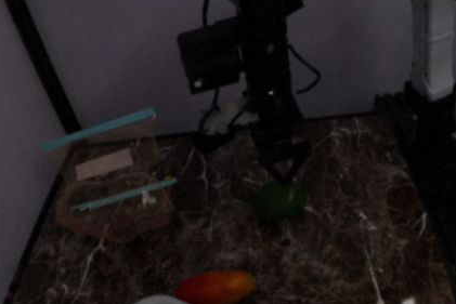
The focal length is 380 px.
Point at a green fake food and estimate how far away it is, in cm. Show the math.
Pixel: (290, 195)
Edge pixels: (263, 216), (298, 181)
Size in the image = √((298 - 263)² + (216 - 181)²) = 49 px
Physical size ≈ 7.6 cm
Distance from the camera = focal length · physical size / size in the image = 380 · 7.6 / 49 = 58.9 cm
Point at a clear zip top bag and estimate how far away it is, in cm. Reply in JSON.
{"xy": [83, 211], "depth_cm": 55.9}
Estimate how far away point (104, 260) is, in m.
0.622
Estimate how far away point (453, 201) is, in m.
0.532
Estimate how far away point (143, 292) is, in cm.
55.8
